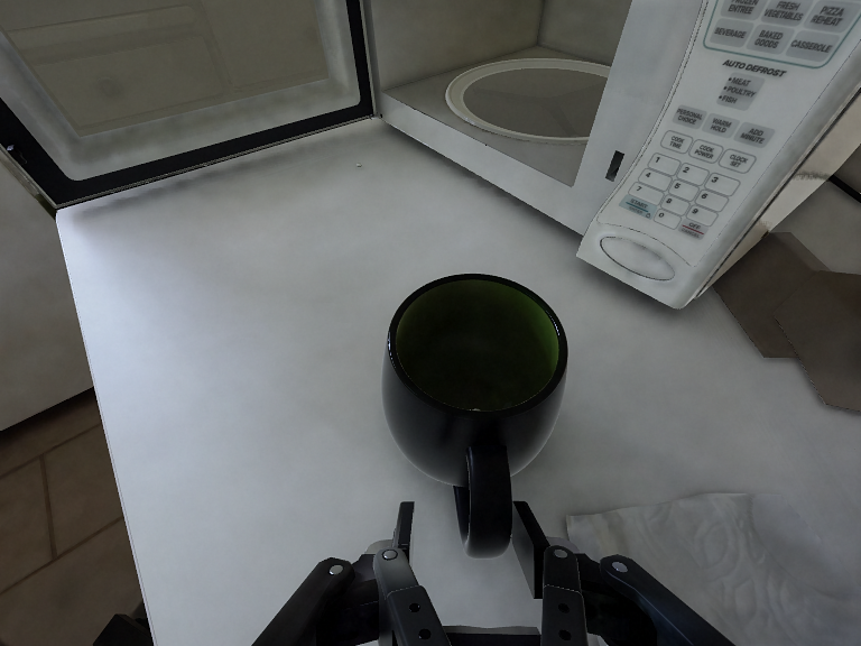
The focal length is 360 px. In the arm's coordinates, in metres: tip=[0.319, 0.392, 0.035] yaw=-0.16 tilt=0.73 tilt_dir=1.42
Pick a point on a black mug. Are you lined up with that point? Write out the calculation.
Black mug: pixel (431, 376)
Spot straight below the gripper: (462, 523)
Gap right in the image ≈ -0.016 m
Gap up in the image ≈ 0.099 m
Image right, in the arm's axes = (cos(yaw), sin(yaw)) = (cos(-0.16), sin(-0.16)) = (0.987, -0.159)
Image up, in the arm's axes = (-sin(yaw), cos(yaw)) = (0.159, 0.987)
Move = gap right * image right + gap up * image up = -0.016 * (0.987, -0.159) + 0.099 * (0.159, 0.987) = (0.000, 0.100) m
Goal = tip + move = (0.319, 0.392) + (0.000, 0.100) = (0.319, 0.492) m
Distance to move = sqrt(0.000^2 + 0.100^2) = 0.100 m
Lined up (within 0.02 m)? 0.100 >= 0.02, so no
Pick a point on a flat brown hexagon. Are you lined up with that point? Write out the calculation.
Flat brown hexagon: pixel (757, 291)
Spot straight below the gripper: (462, 523)
Gap right in the image ≈ 0.294 m
Gap up in the image ≈ 0.201 m
Image right, in the arm's axes = (cos(yaw), sin(yaw)) = (cos(-0.16), sin(-0.16)) = (0.987, -0.159)
Image up, in the arm's axes = (-sin(yaw), cos(yaw)) = (0.159, 0.987)
Move = gap right * image right + gap up * image up = 0.294 * (0.987, -0.159) + 0.201 * (0.159, 0.987) = (0.322, 0.152) m
Goal = tip + move = (0.319, 0.392) + (0.322, 0.152) = (0.641, 0.544) m
Distance to move = sqrt(0.322^2 + 0.152^2) = 0.356 m
Lined up (within 0.02 m)? 0.356 >= 0.02, so no
